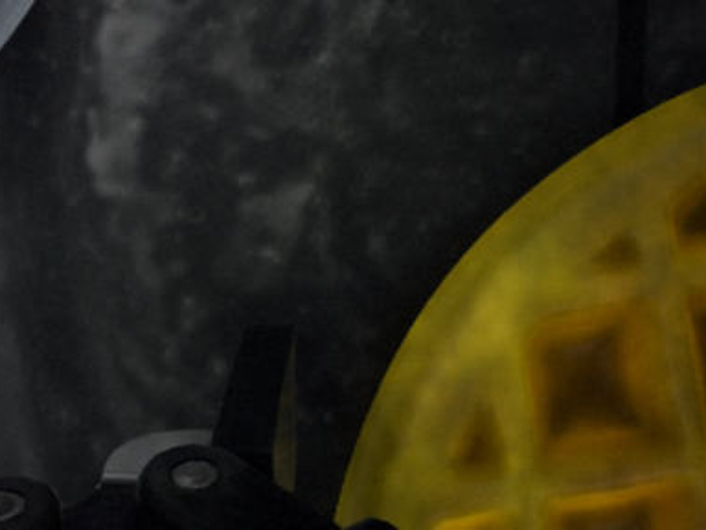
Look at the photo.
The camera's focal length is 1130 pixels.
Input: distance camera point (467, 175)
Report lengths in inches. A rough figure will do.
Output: 7 in from the camera.
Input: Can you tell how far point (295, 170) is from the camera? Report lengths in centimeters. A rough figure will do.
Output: I'd estimate 19 cm.
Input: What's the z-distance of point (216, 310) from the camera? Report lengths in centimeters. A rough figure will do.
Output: It's about 18 cm away.
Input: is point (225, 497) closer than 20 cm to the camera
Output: Yes
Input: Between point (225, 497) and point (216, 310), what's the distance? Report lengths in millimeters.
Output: It's about 76 mm.
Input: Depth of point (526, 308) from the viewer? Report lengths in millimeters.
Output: Somewhere near 150 mm.
